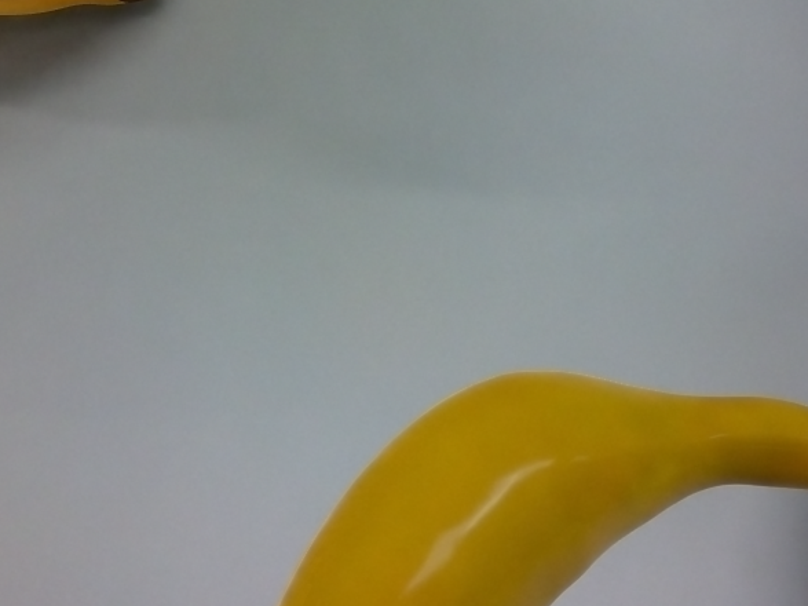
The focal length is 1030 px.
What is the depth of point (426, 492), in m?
0.140
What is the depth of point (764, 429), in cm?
16.2
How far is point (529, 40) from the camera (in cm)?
40.4
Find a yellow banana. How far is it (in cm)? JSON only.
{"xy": [486, 466], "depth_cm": 14.1}
